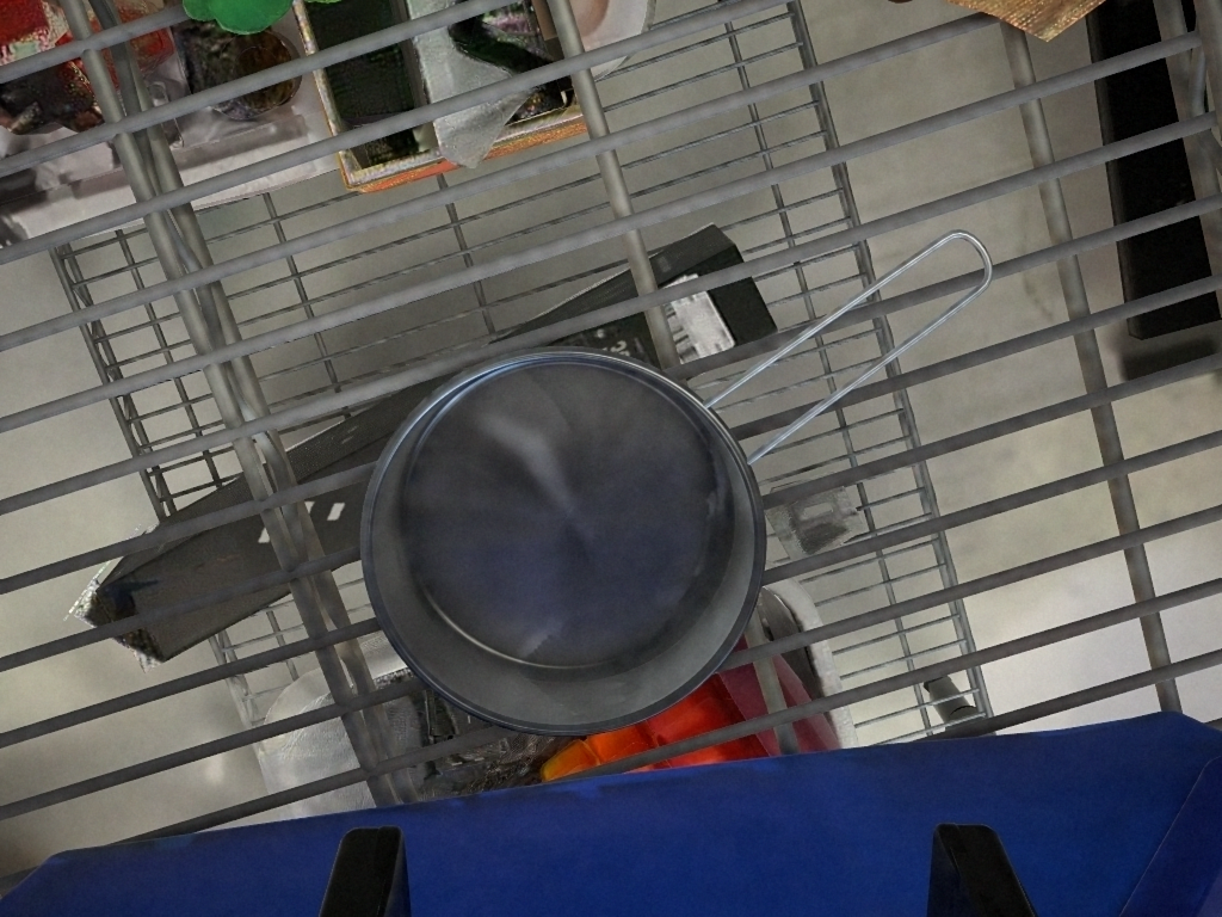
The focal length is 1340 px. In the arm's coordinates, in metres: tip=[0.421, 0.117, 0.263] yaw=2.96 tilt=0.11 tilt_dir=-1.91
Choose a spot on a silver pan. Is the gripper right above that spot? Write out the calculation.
Silver pan: pixel (606, 537)
Where the gripper would land: (627, 501)
Offset right in the picture ≈ -0.005 m
Offset up in the picture ≈ -0.009 m
Picture right, in the arm's axes = (cos(yaw), sin(yaw)) = (cos(2.96), sin(2.96)) = (-0.984, 0.181)
Picture up, in the arm's axes = (-sin(yaw), cos(yaw)) = (-0.181, -0.984)
Move = offset right × picture right + offset up × picture up = -0.005 × (-0.984, 0.181) + (-0.009) × (-0.181, -0.984) = (0.007, 0.008) m
Goal = tip + move = (0.421, 0.117) + (0.007, 0.008) = (0.428, 0.125) m
Length of the move = √(0.007² + 0.008²) = 0.011 m
Lined up (within 0.02 m)? 0.011 < 0.02, so yes
